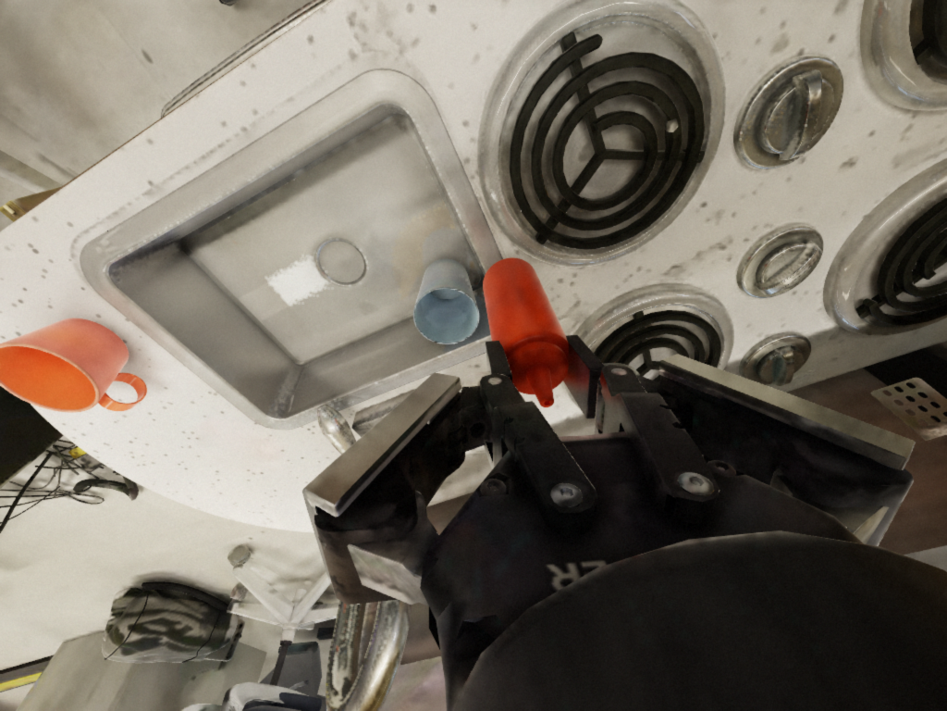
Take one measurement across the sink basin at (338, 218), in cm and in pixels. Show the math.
Physical span ≈ 18.4 cm
Opposite edges: (236, 151), (384, 392)
Apparent span = sqrt((384 - 236)^2 + (392 - 151)^2) = 283 px
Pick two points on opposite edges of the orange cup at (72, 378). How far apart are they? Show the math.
Physical span ≈ 6.4 cm
Opposite edges: (71, 318), (74, 412)
Apparent span = sqrt((74 - 71)^2 + (412 - 318)^2) = 94 px
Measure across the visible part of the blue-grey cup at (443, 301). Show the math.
Physical span ≈ 4.3 cm
Opposite edges: (416, 301), (476, 301)
Apparent span = 476 - 416 = 60 px
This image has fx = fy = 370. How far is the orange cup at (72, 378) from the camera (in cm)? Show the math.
Distance from the camera = focal length * physical span / apparent span = 370 * 6.4 / 94 = 25.2 cm
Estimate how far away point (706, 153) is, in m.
0.203
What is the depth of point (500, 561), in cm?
6.7
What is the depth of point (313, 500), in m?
0.076
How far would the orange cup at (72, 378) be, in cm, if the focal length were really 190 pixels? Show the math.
Distance from the camera = focal length * physical span / apparent span = 190 * 6.4 / 94 = 12.9 cm
